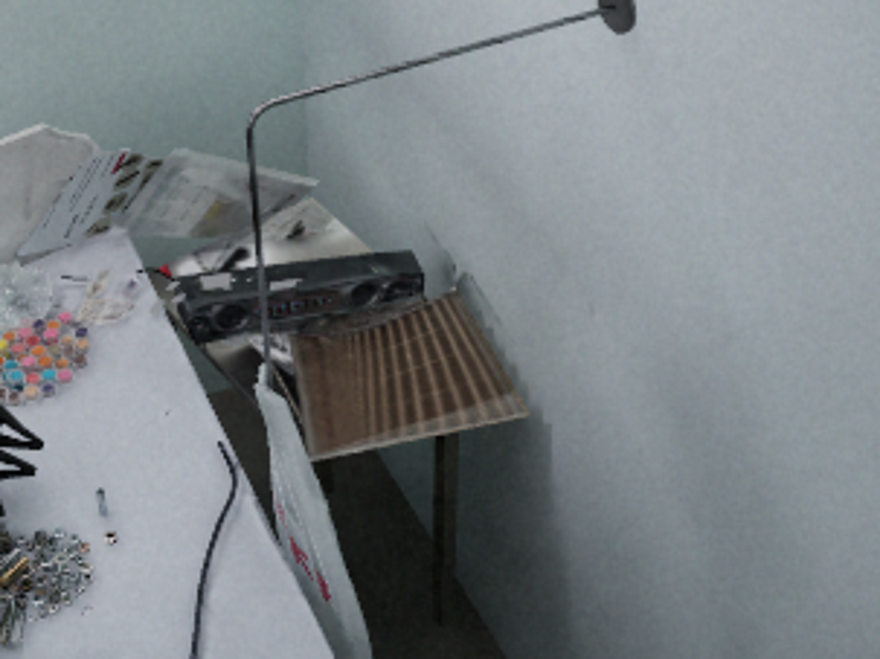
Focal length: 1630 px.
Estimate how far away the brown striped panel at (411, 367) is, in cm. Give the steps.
Physical span ~ 30.2 cm
Opposite edges: (296, 392), (493, 351)
Span in pixels = sqrt((493 - 296)**2 + (392 - 351)**2) = 201 px
Depth = focal length * physical span / span in pixels = 1630 * 30.2 / 201 = 244.9 cm
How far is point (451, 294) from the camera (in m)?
2.479
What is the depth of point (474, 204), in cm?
238.3
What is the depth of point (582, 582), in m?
2.416
